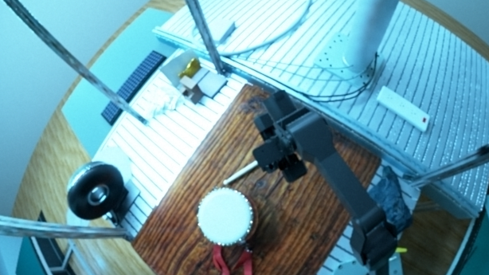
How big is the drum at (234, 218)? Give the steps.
Physical size ≈ 17.2 cm
Edge pixels: (199, 210), (257, 224)
Size in pixels = √((257 − 199)² + (224 − 210)²) = 60 px
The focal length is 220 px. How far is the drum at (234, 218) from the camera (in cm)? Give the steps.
Distance = focal length × physical size / size in pixels = 220 × 17.2 / 60 = 63.1 cm
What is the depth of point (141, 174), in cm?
76.5
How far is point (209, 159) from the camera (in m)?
0.76
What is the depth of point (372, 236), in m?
0.35
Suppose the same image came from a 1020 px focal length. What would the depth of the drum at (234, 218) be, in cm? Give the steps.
Distance = focal length × physical size / size in pixels = 1020 × 17.2 / 60 = 292.4 cm
